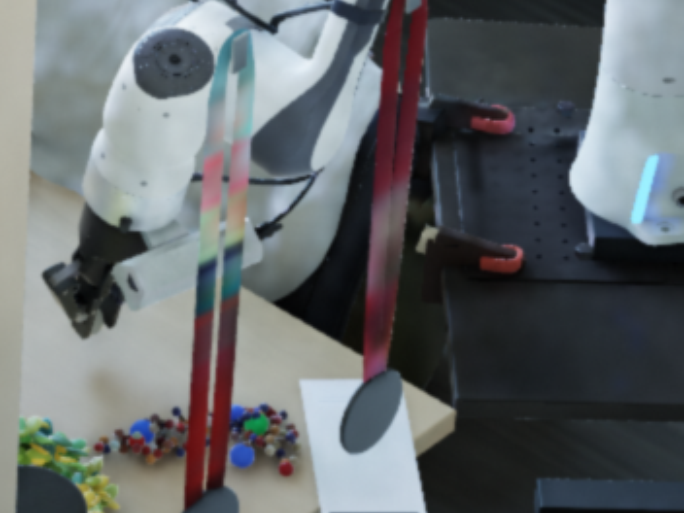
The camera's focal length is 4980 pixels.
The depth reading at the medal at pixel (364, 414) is 13.4 ft.
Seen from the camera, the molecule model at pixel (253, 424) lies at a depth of 14.3 ft.
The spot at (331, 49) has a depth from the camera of 13.8 ft.
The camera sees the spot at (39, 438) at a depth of 14.0 ft.
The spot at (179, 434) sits 14.3 ft from the camera.
